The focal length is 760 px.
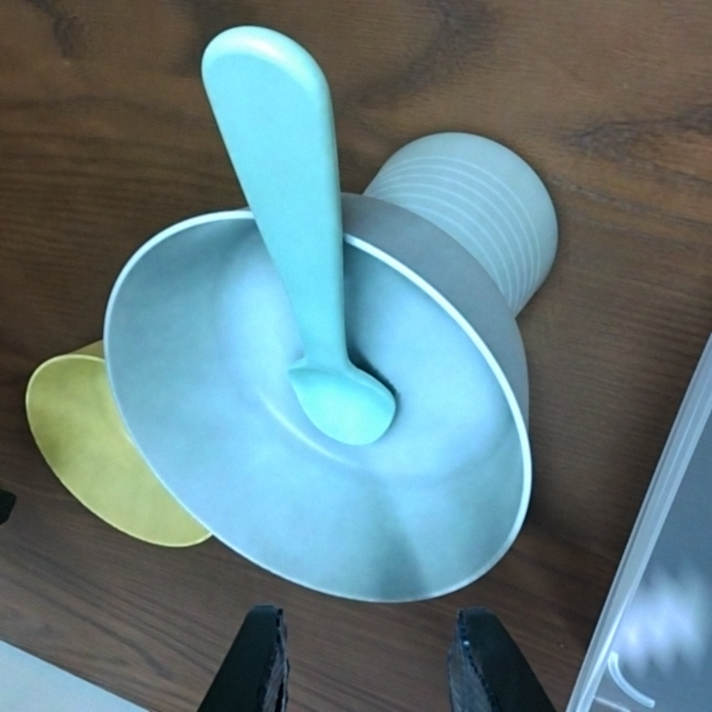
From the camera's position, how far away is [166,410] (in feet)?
0.755

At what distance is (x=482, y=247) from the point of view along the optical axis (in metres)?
0.233

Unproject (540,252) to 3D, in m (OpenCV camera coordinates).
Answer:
(0.064, -0.036, 0.265)

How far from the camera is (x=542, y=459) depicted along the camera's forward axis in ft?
1.105

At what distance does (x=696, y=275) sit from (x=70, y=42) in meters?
0.268

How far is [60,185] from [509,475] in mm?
274

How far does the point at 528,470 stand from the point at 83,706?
2.004 ft

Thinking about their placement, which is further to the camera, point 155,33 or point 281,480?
point 155,33

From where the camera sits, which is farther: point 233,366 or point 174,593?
point 174,593

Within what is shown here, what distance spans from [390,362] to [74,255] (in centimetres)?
23.0

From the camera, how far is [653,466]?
31.5 centimetres

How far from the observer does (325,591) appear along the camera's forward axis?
0.224 metres

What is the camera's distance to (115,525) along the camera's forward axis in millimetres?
416

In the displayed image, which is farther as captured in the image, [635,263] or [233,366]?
[635,263]

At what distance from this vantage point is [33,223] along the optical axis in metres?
0.390

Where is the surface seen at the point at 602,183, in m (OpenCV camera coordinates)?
(0.085, -0.060, 0.264)

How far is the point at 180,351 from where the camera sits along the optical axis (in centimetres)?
23.1

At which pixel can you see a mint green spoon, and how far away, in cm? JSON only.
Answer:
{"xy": [300, 162], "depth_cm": 12.8}
